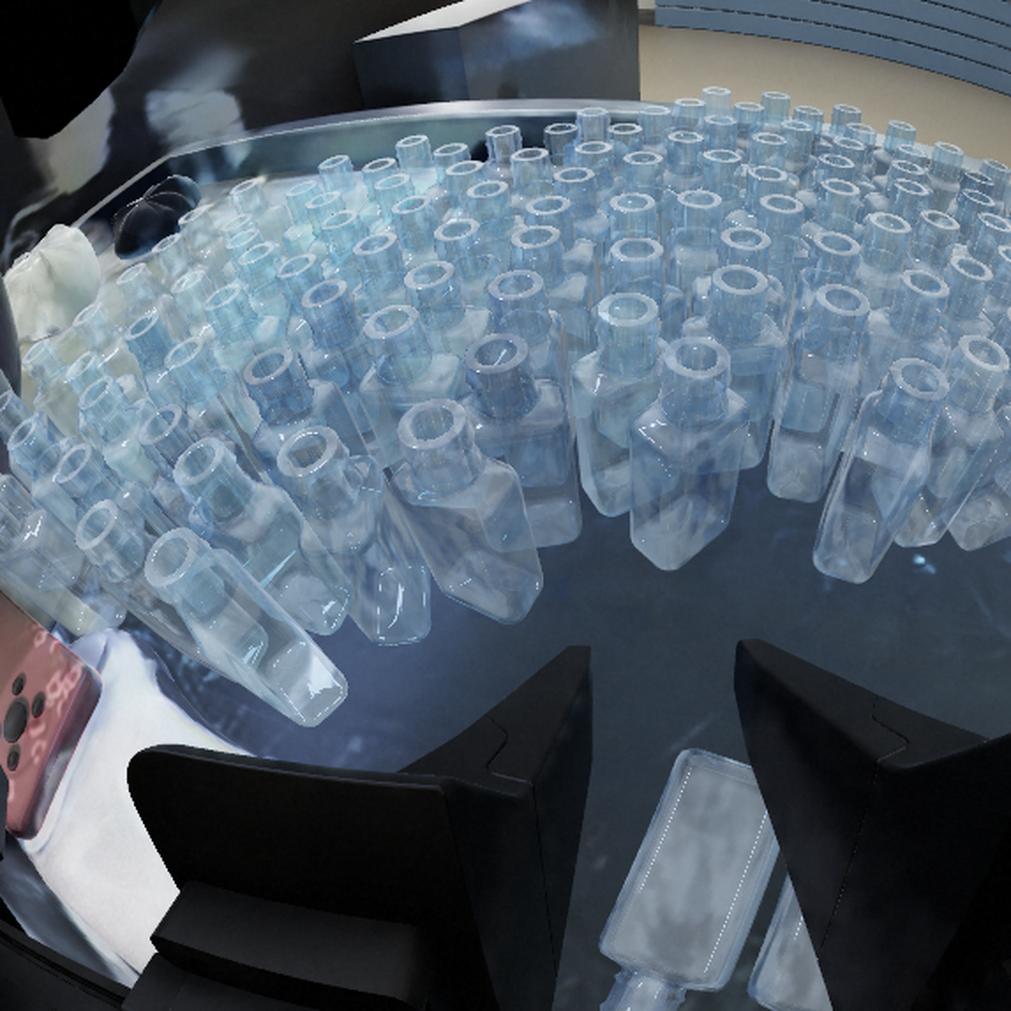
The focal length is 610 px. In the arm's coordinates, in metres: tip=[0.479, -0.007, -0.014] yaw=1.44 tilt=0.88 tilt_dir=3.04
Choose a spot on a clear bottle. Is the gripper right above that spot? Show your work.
Clear bottle: pixel (674, 521)
Spot straight below the gripper: (650, 761)
Error right in the picture ≈ 0.010 m
Error up in the picture ≈ 0.065 m
Picture right, in the arm's axes = (cos(yaw), sin(yaw)) = (cos(1.44), sin(1.44)) = (0.130, 0.991)
Picture up, in the arm's axes = (-sin(yaw), cos(yaw)) = (-0.991, 0.130)
Move = error right × picture right + error up × picture up = 0.010 × (0.130, 0.991) + 0.065 × (-0.991, 0.130) = (-0.063, 0.018) m
New position = tip + move = (0.479, -0.007) + (-0.063, 0.018) = (0.416, 0.011) m
Distance to move = √((-0.063)² + 0.018²) = 0.066 m
Lined up (within 0.02 m)? 0.066 ≥ 0.02, so no
